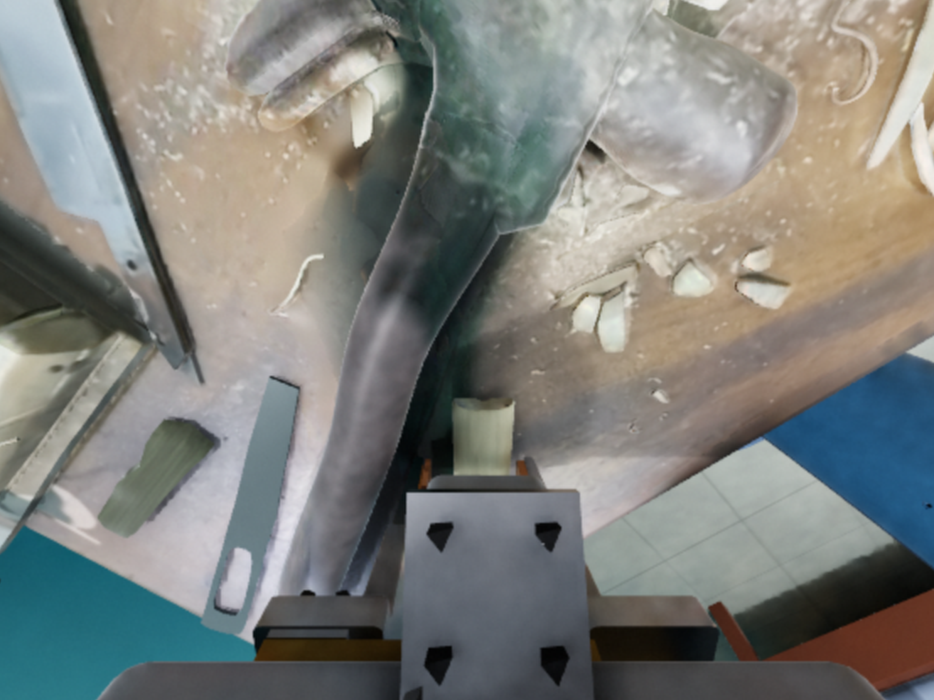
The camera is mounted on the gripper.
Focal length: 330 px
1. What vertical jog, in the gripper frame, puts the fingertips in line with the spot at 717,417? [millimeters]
up: 23
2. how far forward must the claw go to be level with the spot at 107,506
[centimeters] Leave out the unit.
0.7
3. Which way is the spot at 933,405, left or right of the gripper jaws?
right
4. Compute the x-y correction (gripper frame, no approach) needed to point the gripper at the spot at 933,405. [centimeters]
right: 39.9, then down: 3.8
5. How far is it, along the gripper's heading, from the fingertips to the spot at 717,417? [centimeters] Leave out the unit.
0.6
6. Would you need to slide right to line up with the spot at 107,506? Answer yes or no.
no
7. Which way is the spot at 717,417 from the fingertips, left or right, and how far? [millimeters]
right: 105
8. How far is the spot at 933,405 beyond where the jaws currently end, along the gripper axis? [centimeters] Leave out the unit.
13.8
